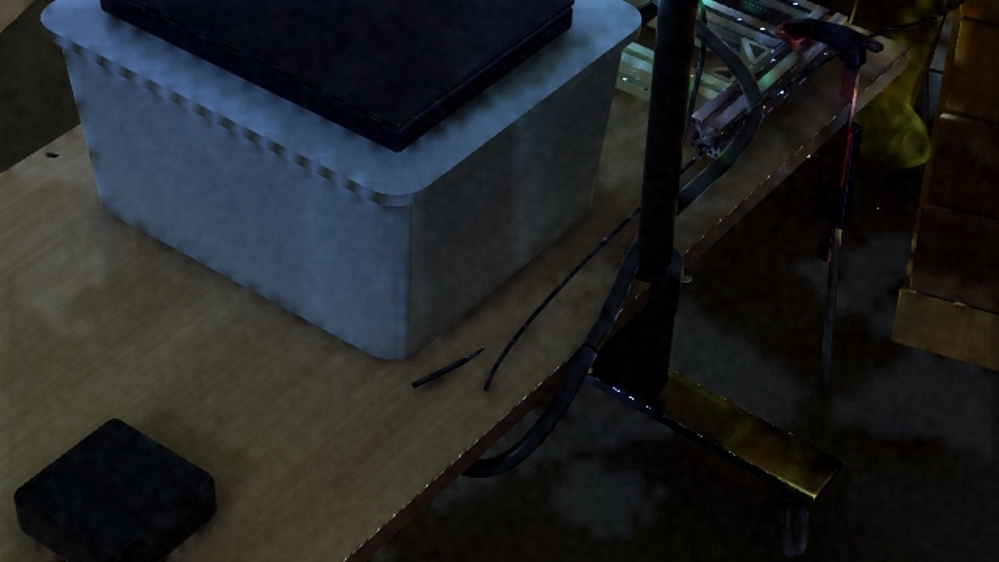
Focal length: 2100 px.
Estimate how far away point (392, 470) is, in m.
1.814
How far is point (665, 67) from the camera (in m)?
1.878
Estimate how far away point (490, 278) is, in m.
1.984
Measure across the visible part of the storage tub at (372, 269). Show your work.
Physical size ≈ 48.5 cm
Edge pixels: (95, 179), (595, 179)
Size in pixels = 595 - 95 = 500 px
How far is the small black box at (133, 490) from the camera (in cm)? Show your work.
Physical size ≈ 12.9 cm
Edge pixels: (52, 552), (180, 456)
Size in pixels = √((180 - 52)² + (552 - 456)²) = 160 px
Depth = focal length · physical size / size in pixels = 2100 · 12.9 / 160 = 169.3 cm
